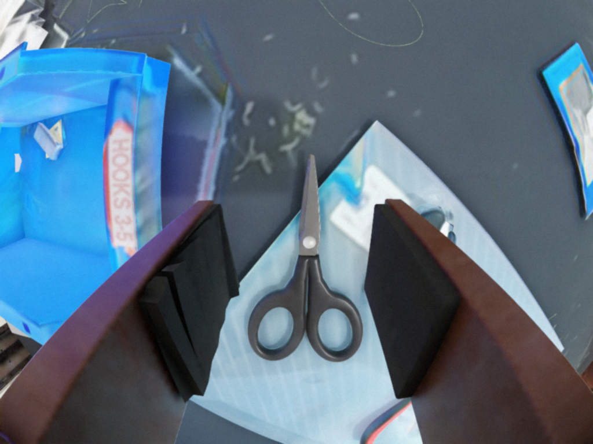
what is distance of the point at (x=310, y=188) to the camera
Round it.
Roughly 0.12m
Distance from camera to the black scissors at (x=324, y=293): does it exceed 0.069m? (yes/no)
Yes
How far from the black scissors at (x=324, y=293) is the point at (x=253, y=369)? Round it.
Roughly 0.08m
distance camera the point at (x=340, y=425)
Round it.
Roughly 0.17m
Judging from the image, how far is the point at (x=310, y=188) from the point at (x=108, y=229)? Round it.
Roughly 0.10m
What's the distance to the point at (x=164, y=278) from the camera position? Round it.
Roughly 0.03m
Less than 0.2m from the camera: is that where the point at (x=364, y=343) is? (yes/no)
Yes
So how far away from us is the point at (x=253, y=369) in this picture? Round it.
Roughly 0.15m
